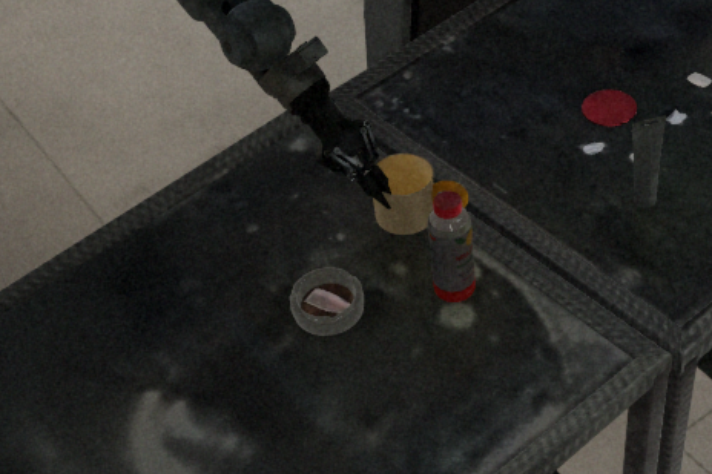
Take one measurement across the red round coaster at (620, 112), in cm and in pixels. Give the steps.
Actual size ≈ 9.0 cm
Edge pixels: (581, 107), (636, 107)
Size in pixels = 636 - 581 = 55 px
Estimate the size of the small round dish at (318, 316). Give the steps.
Actual size ≈ 10.5 cm
Edge pixels: (290, 301), (363, 301)
Size in pixels = 363 - 290 = 73 px
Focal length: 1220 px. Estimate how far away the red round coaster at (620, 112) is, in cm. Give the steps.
Depth = focal length · actual size / size in pixels = 1220 · 9.0 / 55 = 199.6 cm
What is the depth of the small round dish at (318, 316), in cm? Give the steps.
Depth = focal length · actual size / size in pixels = 1220 · 10.5 / 73 = 175.5 cm
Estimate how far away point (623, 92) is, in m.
2.029
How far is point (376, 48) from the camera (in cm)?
236.3
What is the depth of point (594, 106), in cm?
201.2
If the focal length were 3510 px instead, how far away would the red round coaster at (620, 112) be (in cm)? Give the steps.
Depth = focal length · actual size / size in pixels = 3510 · 9.0 / 55 = 574.4 cm
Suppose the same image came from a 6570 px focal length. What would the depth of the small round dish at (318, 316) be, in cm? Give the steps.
Depth = focal length · actual size / size in pixels = 6570 · 10.5 / 73 = 945.0 cm
